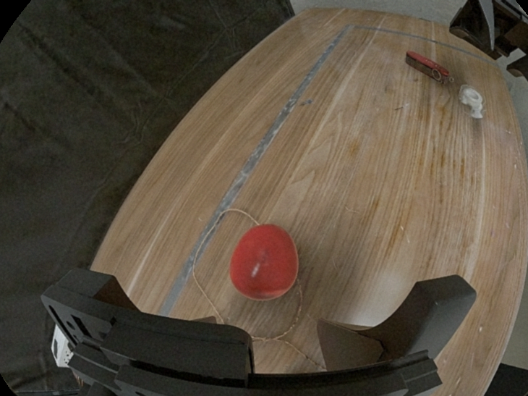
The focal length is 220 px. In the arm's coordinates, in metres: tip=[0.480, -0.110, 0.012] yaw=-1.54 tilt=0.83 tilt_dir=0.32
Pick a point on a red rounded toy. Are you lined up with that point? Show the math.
Red rounded toy: at (262, 272)
Where the gripper would land if lowered straight down: (295, 315)
Gap right in the picture ≈ -0.019 m
Gap up in the picture ≈ 0.045 m
Picture right, in the arm's axes = (cos(yaw), sin(yaw)) = (cos(-1.54), sin(-1.54)) = (0.031, -1.000)
Picture up, in the arm's axes = (-sin(yaw), cos(yaw)) = (1.000, 0.031)
Move = gap right * picture right + gap up * picture up = -0.019 * (0.031, -1.000) + 0.045 * (1.000, 0.031) = (0.044, 0.020) m
Target = tip + move = (0.480, -0.110) + (0.044, 0.020) = (0.524, -0.090) m
Distance to move = sqrt(0.044^2 + 0.020^2) = 0.048 m
Lined up (within 0.02 m)? 0.048 >= 0.02, so no
